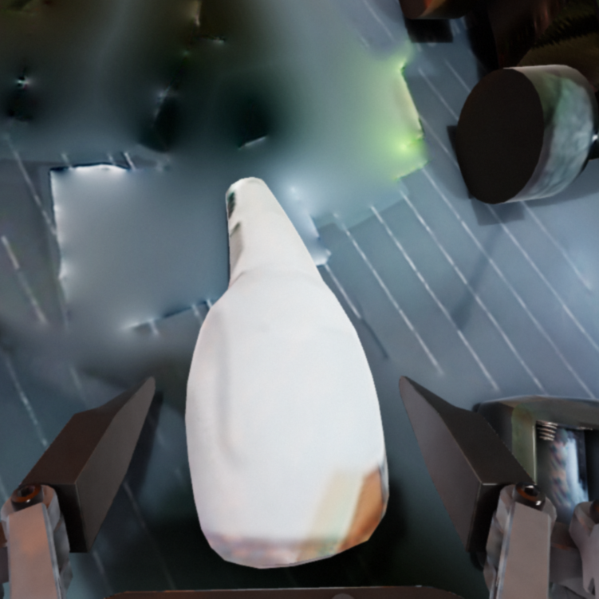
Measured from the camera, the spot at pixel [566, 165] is 187 mm away.
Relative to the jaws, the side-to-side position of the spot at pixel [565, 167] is 129 mm right.
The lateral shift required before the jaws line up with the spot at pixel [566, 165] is 129 mm right.
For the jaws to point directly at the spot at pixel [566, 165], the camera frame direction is up.
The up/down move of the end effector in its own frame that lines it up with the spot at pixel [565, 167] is 72 mm up.
